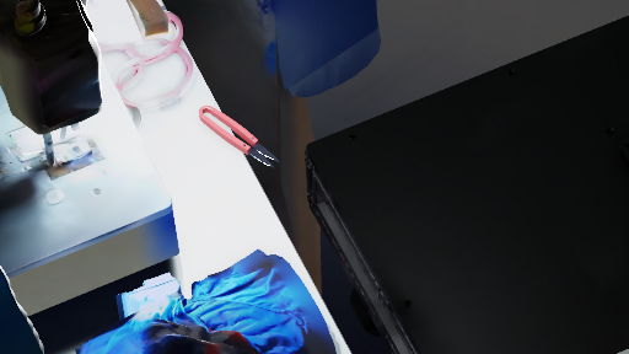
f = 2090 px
From the camera, how far is the sewing machine at (50, 282)? No need to be exact.
=> approx. 2.0 m
how far away is the looped cord at (178, 91) from the camera in this shot
No need to be exact.
=> approx. 2.2 m
Give me the range from the camera to the thread snips at (238, 144). No need to be exact.
=> approx. 2.1 m
